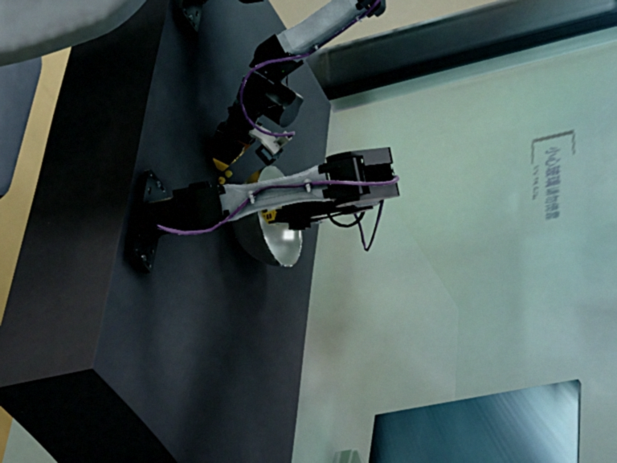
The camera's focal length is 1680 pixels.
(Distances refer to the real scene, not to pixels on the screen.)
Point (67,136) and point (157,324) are 1.5 feet apart.
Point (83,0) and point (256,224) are 2.3 feet apart.
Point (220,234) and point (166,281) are 0.9 feet apart.
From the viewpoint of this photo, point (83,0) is 9.1 feet away.
